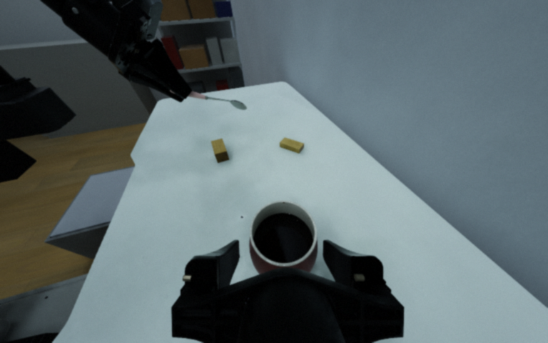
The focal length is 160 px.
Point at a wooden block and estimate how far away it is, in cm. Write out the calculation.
Location: (284, 143)
Endpoints: (280, 141), (303, 149)
Size in the image = sqrt((303 - 280)^2 + (149 - 141)^2) = 24 px
Physical size: about 6.2 cm
Distance = focal length * physical size / size in the image = 160 * 6.2 / 24 = 41.3 cm
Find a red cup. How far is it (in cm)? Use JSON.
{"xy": [276, 243], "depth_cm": 20.6}
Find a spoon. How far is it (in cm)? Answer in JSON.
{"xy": [235, 103], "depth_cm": 34.9}
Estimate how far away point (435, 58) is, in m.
0.242
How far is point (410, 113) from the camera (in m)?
0.294
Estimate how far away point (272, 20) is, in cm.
78.4
